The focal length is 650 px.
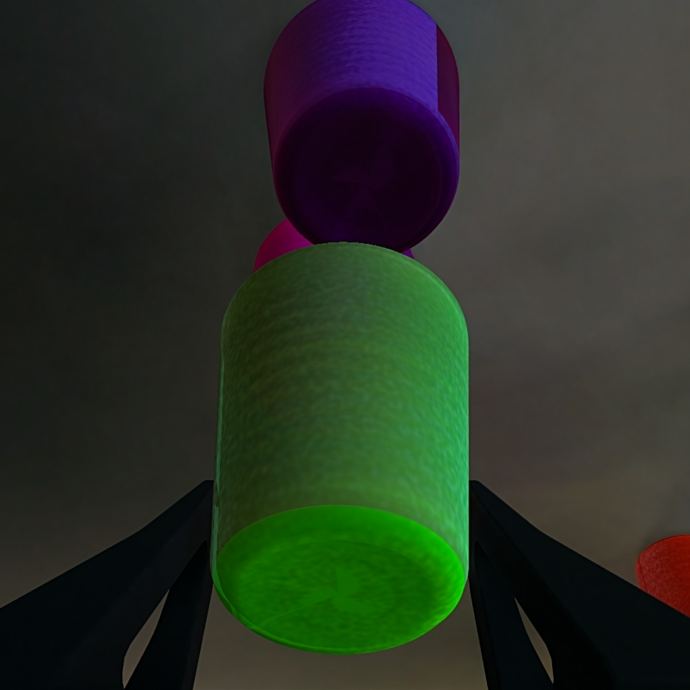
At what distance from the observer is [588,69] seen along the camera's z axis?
0.803 ft

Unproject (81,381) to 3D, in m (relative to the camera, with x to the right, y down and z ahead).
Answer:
(-0.138, 0.019, 0.338)

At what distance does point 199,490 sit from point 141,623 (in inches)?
1.69

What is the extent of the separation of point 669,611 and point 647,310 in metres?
0.247

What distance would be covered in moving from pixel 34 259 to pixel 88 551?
0.725 feet

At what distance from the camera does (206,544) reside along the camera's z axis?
145 mm

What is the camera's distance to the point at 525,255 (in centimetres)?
29.3

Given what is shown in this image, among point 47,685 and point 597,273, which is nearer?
point 47,685

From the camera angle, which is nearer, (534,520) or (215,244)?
(215,244)

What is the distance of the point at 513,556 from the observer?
0.377ft

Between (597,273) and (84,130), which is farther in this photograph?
(597,273)

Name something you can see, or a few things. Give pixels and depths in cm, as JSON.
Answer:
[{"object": "green plastic cup", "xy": [327, 517], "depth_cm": 11.8}, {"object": "purple plastic cup", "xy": [382, 120], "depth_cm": 17.4}]

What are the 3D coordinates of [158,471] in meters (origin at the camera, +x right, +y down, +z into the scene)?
(-0.109, 0.075, 0.380)

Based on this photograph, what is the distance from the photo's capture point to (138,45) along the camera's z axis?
0.240 meters

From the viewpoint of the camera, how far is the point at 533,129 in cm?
25.8

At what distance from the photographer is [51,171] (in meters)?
0.269

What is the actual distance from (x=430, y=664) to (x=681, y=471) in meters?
0.261

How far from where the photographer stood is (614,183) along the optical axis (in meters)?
0.272
